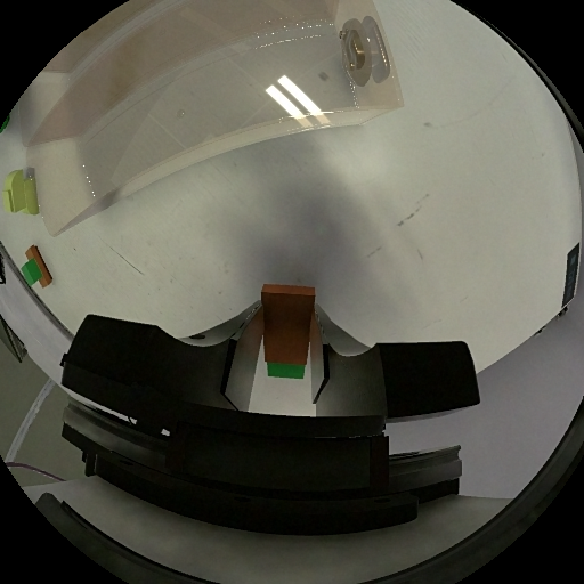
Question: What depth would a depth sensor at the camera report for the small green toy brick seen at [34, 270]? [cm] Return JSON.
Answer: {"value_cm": 17.3}

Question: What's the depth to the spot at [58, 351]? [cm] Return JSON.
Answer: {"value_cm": 33.1}

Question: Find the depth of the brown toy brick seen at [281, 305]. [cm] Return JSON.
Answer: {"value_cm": 13.8}

